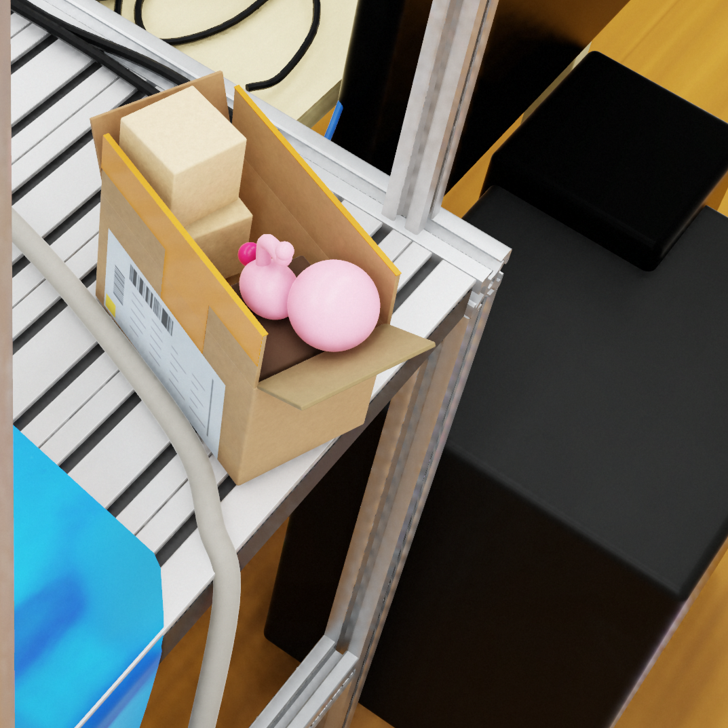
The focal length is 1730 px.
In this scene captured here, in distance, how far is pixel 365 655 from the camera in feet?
5.143

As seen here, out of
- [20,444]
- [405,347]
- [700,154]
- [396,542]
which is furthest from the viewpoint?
[700,154]

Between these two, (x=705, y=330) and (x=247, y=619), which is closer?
(x=705, y=330)

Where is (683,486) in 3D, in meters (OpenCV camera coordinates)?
(0.260, 0.100, 1.412)

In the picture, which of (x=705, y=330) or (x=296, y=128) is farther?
(x=705, y=330)

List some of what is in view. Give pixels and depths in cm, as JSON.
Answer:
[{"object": "pink toy", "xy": [337, 317], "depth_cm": 92.4}]

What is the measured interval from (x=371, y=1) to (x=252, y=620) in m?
0.833

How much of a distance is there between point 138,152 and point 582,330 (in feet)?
2.058

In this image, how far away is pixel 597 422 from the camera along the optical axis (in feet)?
4.717

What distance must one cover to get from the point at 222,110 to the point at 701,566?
1.899ft

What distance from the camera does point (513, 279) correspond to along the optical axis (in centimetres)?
152.0

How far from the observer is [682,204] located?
5.139 feet

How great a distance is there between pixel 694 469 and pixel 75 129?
587 millimetres

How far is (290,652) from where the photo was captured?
1776mm

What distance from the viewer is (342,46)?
1.298 m

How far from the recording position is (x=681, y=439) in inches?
56.72

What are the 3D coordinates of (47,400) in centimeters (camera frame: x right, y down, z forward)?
(-19.0, 2.2, 103.9)

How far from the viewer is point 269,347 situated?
0.952 meters
